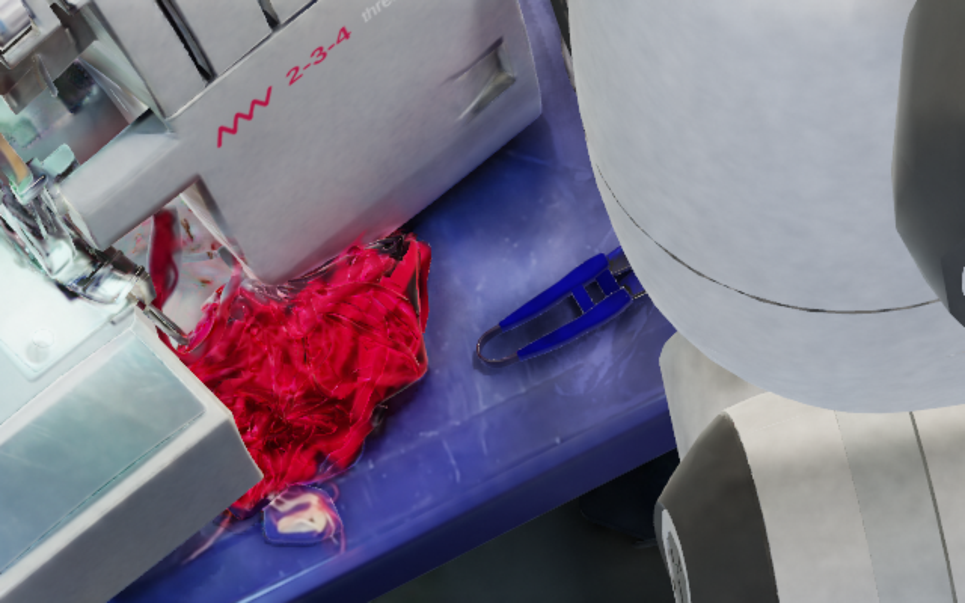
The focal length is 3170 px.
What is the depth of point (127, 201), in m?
1.053
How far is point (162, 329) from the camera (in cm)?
108.3
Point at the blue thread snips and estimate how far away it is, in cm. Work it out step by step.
Position in the image: (618, 263)
Edges: (542, 291), (574, 339)
Size in pixels = √((574 - 542)² + (339 - 291)²) = 58 px
Physical size ≈ 2.2 cm
Distance from the camera = focal length · physical size / size in pixels = 3170 · 2.2 / 58 = 120.2 cm
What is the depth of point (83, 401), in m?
1.062
